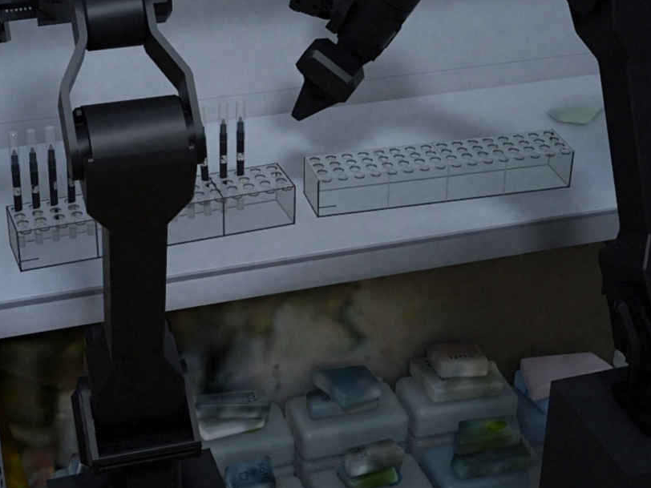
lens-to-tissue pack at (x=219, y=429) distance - 186 cm.
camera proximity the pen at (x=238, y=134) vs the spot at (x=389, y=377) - The pen at (x=238, y=134).
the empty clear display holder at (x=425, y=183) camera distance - 152 cm.
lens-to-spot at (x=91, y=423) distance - 101 cm.
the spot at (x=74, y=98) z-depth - 164 cm.
